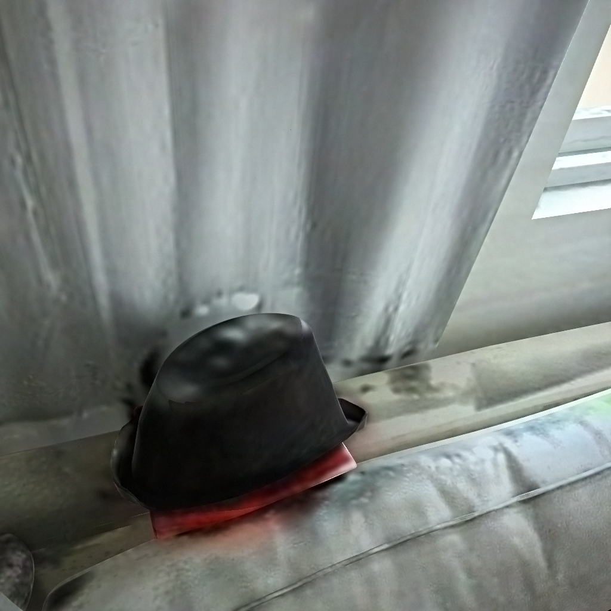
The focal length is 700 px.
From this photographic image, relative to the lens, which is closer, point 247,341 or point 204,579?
point 204,579

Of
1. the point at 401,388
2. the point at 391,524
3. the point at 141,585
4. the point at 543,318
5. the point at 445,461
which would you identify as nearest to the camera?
the point at 141,585

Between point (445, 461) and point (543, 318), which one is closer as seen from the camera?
point (445, 461)

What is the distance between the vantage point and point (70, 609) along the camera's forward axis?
0.578 meters

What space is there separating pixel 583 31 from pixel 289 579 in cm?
56.6

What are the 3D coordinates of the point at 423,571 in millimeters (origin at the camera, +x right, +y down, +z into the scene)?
(109, 246, 648)

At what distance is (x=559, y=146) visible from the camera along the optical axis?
75.5 cm

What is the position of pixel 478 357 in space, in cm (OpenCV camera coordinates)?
(21.1, 6.3, 85.3)

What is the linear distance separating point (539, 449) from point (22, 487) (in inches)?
20.53

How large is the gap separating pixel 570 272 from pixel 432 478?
0.400 m

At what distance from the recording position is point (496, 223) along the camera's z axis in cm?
81.6

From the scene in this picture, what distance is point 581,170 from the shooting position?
869 mm

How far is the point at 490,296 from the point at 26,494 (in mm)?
598

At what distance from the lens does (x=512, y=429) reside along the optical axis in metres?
0.743

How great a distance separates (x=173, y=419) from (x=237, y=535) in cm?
12.4

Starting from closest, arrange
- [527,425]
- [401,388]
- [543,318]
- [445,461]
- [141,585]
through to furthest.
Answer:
[141,585] → [445,461] → [527,425] → [401,388] → [543,318]

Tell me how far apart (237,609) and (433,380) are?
0.355m

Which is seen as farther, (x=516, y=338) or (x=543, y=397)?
(x=516, y=338)

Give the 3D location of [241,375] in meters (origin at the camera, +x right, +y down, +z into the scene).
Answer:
(-0.055, 0.061, 0.611)

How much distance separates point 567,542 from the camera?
69.6cm

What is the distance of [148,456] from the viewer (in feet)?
2.017

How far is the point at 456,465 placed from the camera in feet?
2.282

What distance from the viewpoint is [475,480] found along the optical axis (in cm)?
68.8
